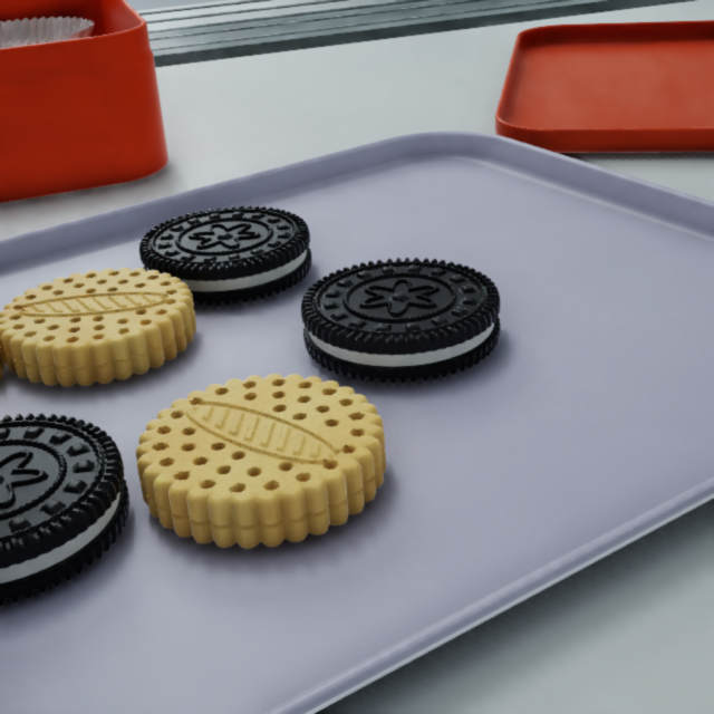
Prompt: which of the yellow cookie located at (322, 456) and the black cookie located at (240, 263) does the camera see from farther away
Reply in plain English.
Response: Between the yellow cookie located at (322, 456) and the black cookie located at (240, 263), the more distant from the lens is the black cookie.

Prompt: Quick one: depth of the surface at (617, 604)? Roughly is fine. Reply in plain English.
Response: The distance from the camera to the surface at (617, 604) comes out to 7 inches.

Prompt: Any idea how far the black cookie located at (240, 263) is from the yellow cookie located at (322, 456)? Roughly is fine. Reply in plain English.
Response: The segment joining the black cookie located at (240, 263) and the yellow cookie located at (322, 456) has a length of 4 inches.

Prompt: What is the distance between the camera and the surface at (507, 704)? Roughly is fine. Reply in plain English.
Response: The surface at (507, 704) is at a depth of 7 inches.

